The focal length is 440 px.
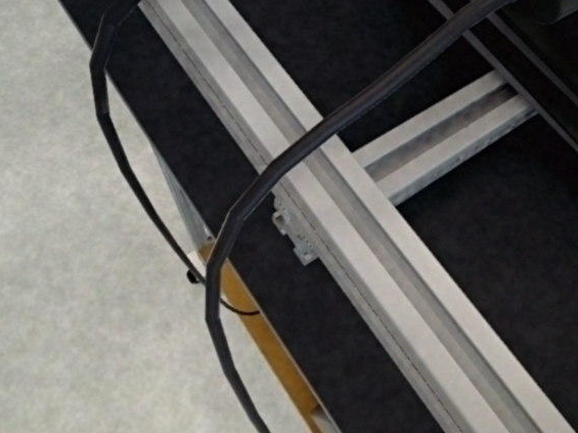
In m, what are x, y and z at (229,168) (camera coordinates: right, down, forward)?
(-0.021, -0.017, 0.153)

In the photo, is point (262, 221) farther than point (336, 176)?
Yes

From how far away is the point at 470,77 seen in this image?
0.177m

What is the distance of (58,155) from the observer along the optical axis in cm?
84.5

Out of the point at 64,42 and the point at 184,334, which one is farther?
the point at 64,42

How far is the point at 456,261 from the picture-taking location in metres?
0.146

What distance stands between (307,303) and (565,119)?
101mm

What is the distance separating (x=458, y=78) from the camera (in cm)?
17.6

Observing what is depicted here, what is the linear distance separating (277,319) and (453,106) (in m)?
0.092

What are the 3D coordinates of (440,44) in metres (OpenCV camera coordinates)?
(0.029, -0.033, 0.082)

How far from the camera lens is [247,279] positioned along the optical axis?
0.139 meters

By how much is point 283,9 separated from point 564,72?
11.0 cm

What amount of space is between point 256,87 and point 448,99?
67mm

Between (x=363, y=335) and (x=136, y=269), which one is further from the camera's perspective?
(x=136, y=269)

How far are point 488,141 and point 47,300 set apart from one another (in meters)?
0.776

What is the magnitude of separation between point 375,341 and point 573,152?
0.110 m

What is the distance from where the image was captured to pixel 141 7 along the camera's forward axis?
5.85 inches

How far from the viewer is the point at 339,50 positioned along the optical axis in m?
0.177

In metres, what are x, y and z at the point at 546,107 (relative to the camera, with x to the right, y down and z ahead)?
(0.083, -0.035, 0.138)

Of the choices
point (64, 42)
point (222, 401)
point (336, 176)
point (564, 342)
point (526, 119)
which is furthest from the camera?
point (64, 42)

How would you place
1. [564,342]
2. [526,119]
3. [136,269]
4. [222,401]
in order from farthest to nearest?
[136,269] > [222,401] > [526,119] > [564,342]

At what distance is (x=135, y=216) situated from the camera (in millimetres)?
811

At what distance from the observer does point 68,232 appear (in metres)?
0.790
